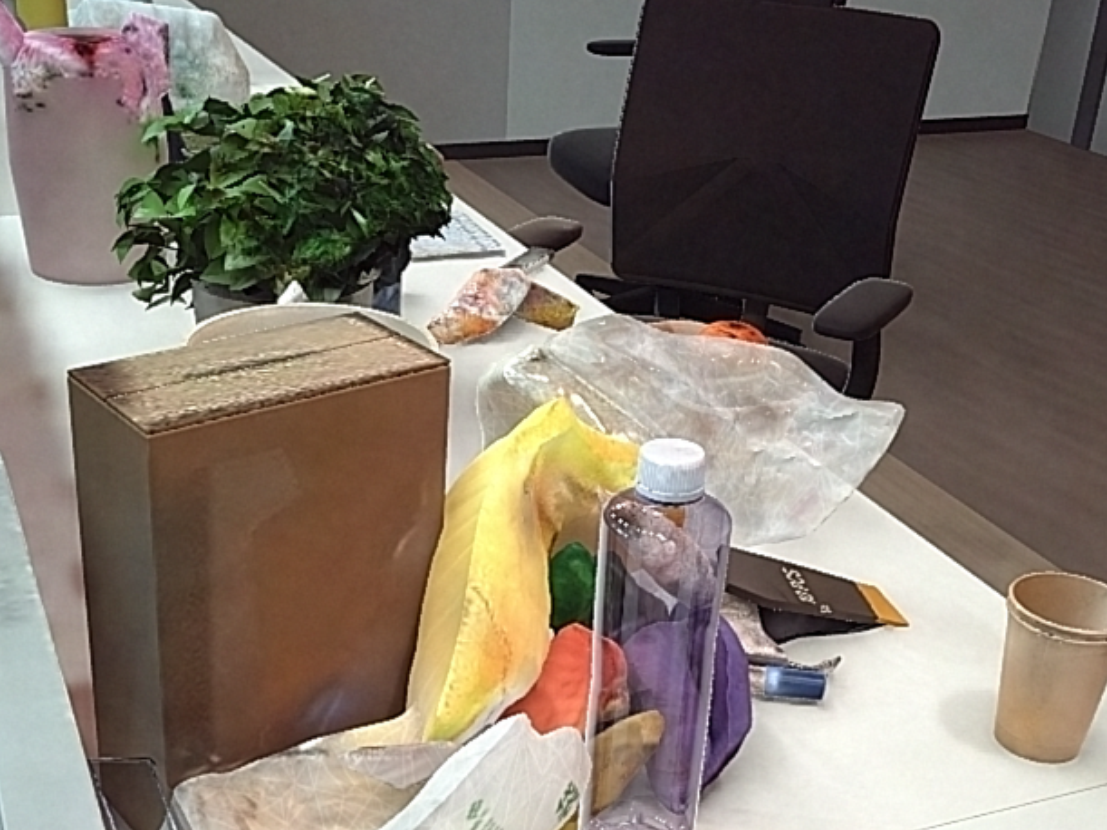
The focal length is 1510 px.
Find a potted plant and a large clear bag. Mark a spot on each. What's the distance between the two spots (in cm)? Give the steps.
Potted plant: pixel (345, 196), depth ≈ 110.5 cm
Large clear bag: pixel (767, 490), depth ≈ 101.0 cm
Offset in the image plane ≈ 36.9 cm
Depth offset = 110.5 - 101.0 = 9.5 cm
Straight-line distance = √(offset in the image plane² + depth offset²) = √(36.9² + 9.5²) = 38.1 cm
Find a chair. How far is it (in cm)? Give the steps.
Position in the image: (828, 220)
Edge pixels: (618, 132), (910, 164)
Apparent size = √((910 - 618)² + (164 - 132)²) = 294 px
Physical size ≈ 47.5 cm
Distance = focal length × physical size / apparent size = 1510 × 47.5 / 294 = 244.0 cm
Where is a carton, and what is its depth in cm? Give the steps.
Position in the image: (274, 622)
Edge pixels: (83, 565), (440, 536)
Apparent size = √((440 - 83)² + (565 - 536)²) = 358 px
Physical size ≈ 18.3 cm
Distance = focal length × physical size / apparent size = 1510 × 18.3 / 358 = 77.2 cm
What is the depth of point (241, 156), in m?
1.136
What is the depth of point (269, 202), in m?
1.111
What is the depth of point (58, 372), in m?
1.403
